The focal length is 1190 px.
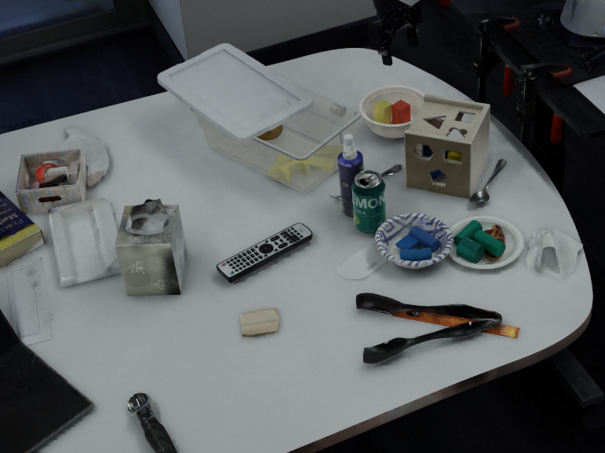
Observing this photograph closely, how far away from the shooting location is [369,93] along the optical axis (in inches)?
103.74

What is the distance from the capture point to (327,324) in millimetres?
2192

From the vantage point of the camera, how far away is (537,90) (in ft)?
8.063

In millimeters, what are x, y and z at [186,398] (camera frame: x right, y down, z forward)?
(-203, 301, 2083)

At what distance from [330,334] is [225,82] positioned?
70.4cm

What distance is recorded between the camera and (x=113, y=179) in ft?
8.440

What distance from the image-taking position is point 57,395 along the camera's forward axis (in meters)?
2.095

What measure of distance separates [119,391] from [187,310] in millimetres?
222

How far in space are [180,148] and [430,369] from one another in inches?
33.59

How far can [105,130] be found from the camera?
106.88 inches

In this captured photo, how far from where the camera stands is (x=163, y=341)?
2.192m

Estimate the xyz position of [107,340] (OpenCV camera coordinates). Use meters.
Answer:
(-0.361, 0.212, 2.205)

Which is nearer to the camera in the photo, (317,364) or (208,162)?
(317,364)

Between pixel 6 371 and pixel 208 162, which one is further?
pixel 208 162

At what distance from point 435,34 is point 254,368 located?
2.434m

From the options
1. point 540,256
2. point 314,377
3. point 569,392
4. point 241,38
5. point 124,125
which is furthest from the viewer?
point 241,38

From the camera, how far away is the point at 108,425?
6.730 feet
